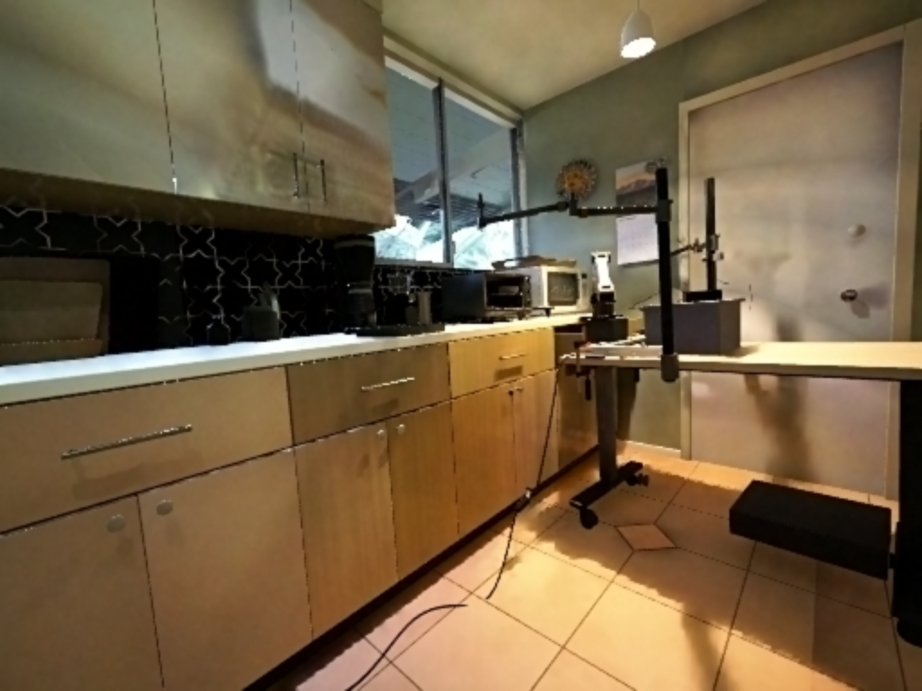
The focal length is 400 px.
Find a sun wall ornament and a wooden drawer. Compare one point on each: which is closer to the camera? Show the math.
Sun wall ornament: pixel (577, 175), depth ≈ 268.7 cm
Wooden drawer: pixel (472, 371), depth ≈ 157.3 cm
Depths: 157.3 < 268.7
Closer to the camera: wooden drawer
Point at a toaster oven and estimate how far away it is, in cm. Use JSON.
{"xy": [483, 305], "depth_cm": 196.4}
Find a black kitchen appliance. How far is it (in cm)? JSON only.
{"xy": [355, 269], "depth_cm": 166.4}
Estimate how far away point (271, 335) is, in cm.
150.5
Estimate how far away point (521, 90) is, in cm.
267.9
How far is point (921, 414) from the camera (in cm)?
116.9
